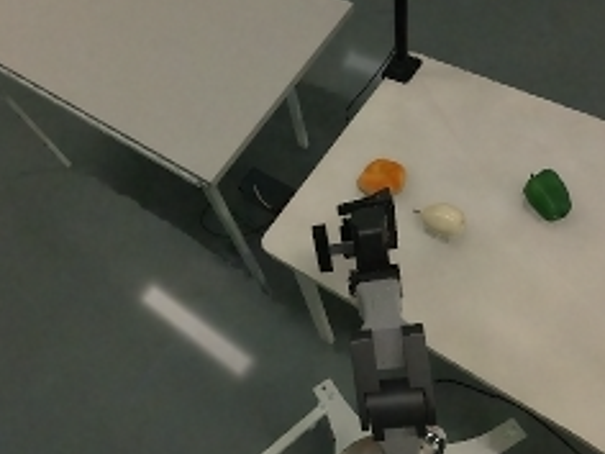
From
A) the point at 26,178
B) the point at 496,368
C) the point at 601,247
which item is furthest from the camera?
the point at 26,178

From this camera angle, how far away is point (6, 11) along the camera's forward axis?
1.77 m

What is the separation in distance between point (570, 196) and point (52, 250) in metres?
1.90

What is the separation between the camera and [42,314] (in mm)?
2102

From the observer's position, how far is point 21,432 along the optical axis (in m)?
1.88

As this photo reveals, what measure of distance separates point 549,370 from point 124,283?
1576 mm

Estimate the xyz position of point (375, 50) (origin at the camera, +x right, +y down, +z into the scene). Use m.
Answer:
(0.277, -0.702, 2.444)

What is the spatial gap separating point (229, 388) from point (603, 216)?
48.19 inches

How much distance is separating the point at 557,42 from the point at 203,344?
1734 millimetres

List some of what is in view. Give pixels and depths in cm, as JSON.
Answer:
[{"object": "orange bread roll", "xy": [378, 168], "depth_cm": 123.1}, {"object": "side table", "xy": [149, 16], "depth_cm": 164.0}, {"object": "green bell pepper", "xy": [549, 196], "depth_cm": 112.0}]

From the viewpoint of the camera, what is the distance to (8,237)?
7.569ft

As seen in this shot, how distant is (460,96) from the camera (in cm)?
133.7

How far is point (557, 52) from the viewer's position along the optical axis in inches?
90.04

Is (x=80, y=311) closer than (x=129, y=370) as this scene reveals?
No

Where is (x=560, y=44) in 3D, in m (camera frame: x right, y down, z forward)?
(0.938, -0.654, 2.302)

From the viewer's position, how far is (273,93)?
4.697ft

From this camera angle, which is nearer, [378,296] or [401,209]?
[378,296]

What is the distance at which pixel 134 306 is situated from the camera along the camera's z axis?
2.06 metres
